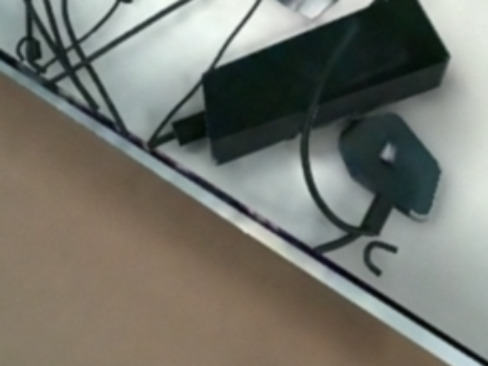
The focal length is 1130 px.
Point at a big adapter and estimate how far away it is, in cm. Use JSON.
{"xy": [386, 52], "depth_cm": 93.2}
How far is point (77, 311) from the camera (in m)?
0.87
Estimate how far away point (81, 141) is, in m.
0.92
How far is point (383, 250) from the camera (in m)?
0.91
